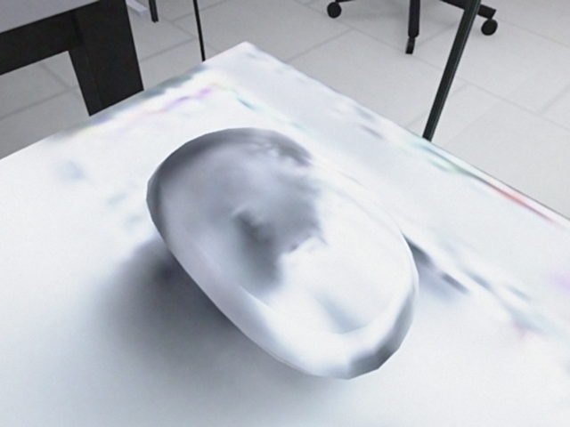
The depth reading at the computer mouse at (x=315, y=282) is 14.8 cm.
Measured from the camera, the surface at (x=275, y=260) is 15.2 cm away.
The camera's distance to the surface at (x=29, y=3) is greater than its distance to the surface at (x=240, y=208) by 16.8 cm.
